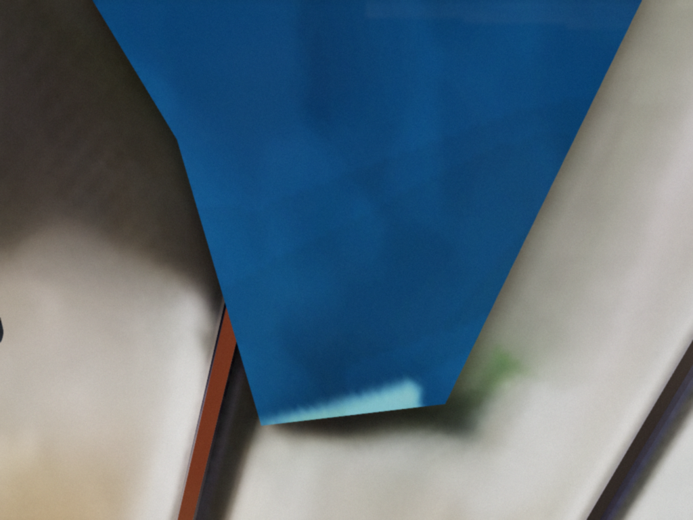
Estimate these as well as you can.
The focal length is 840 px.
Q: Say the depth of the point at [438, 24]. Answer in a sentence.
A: It's 8.6 cm away.
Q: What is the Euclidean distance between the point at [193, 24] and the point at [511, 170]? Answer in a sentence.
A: I'd say 3.8 cm.
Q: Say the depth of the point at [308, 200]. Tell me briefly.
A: 9.5 cm or so.
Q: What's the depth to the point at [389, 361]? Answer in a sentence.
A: It's about 10.7 cm away.
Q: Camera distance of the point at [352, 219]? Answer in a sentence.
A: Its depth is about 9.7 cm.
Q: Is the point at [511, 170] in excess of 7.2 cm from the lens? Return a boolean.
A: True
